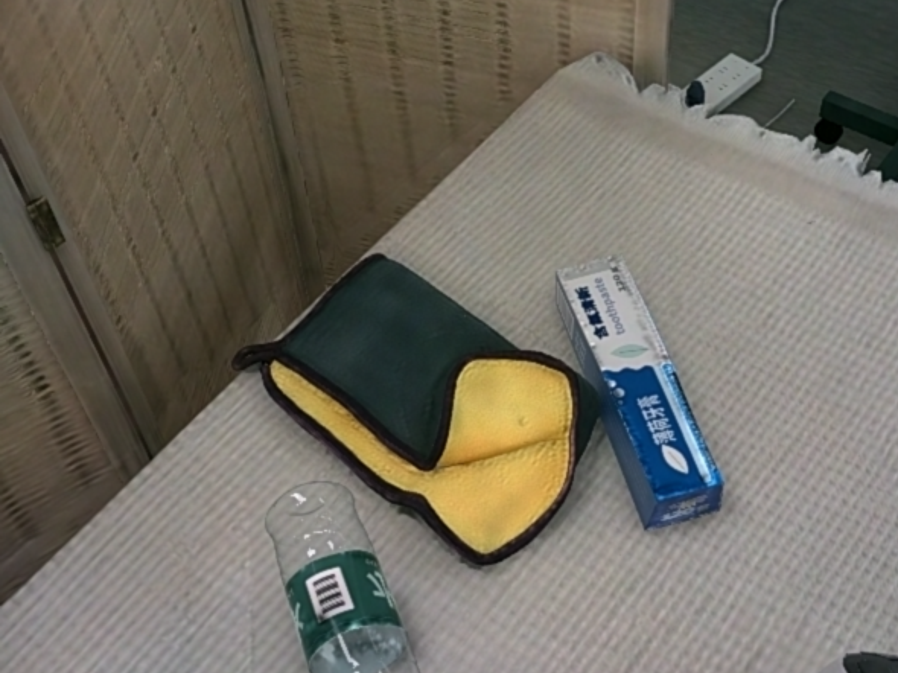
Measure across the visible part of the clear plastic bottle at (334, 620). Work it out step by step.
Actual size ≈ 6.1 cm
Endpoints: (298, 633), (394, 601)
Size in the image = √((394 − 298)² + (633 − 601)²) = 101 px
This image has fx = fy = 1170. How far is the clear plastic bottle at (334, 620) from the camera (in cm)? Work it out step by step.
Distance from the camera = focal length × actual size / size in the image = 1170 × 6.1 / 101 = 70.7 cm
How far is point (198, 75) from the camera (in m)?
1.20
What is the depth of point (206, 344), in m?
1.24
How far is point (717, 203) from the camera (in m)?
1.06
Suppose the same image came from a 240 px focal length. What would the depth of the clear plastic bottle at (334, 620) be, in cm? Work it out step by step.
Distance from the camera = focal length × actual size / size in the image = 240 × 6.1 / 101 = 14.5 cm
